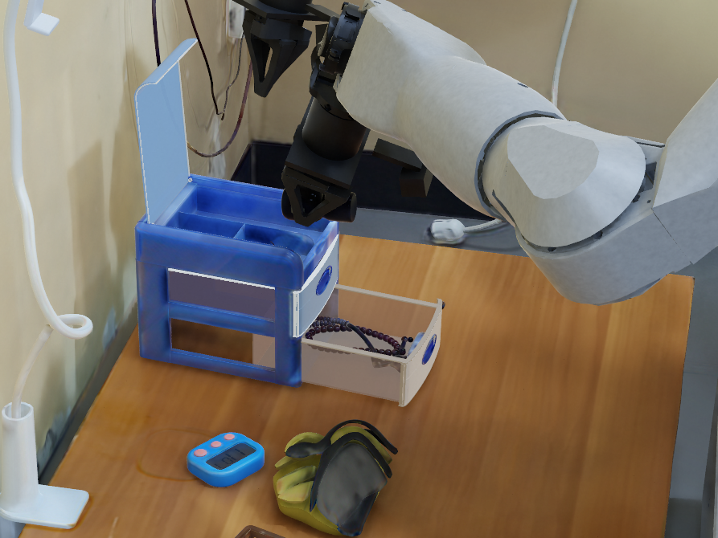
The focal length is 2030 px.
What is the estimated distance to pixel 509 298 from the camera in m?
2.274

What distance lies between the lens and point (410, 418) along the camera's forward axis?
2.069 meters

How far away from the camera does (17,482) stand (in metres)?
1.903

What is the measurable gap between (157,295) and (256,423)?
17.5 centimetres

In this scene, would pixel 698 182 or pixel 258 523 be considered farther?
pixel 258 523

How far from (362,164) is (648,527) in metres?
1.123

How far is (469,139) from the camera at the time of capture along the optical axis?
5.182ft

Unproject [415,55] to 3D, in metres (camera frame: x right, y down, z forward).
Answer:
(0.047, -0.179, 1.698)

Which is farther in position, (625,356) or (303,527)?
(625,356)

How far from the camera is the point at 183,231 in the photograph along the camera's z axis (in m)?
2.068

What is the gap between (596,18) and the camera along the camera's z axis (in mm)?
2766

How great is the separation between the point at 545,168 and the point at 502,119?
0.345 feet

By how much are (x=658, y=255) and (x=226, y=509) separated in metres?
0.641

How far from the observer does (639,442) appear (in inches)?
80.34

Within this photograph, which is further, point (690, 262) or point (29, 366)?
point (29, 366)

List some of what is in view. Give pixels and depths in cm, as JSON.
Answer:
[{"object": "blue storage box", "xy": [231, 260], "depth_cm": 205.9}, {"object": "white cord", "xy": [563, 46], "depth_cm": 273.6}, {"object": "blue digital timer", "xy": [231, 462], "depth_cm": 197.6}, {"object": "dark bead necklaces", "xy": [343, 324], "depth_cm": 219.3}, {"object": "brown plastic basket", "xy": [248, 534], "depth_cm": 179.9}]

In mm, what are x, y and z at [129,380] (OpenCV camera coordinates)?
(-240, 116, 2121)

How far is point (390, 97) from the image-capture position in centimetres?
171.1
